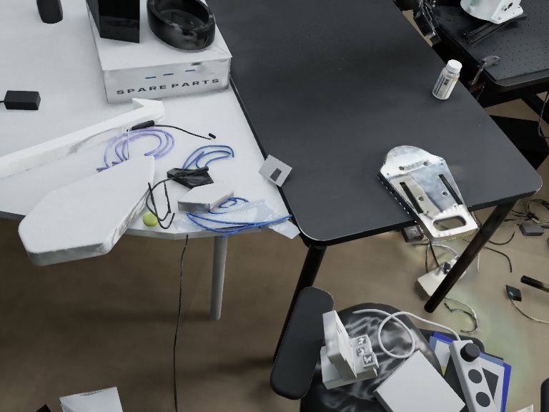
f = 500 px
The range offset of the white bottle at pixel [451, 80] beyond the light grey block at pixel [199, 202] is 30 cm.
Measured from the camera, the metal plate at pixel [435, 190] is 122 cm away.
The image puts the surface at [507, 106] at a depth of 271 cm.
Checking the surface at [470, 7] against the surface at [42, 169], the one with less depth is the surface at [42, 169].
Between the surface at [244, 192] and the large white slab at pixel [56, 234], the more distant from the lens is the surface at [244, 192].
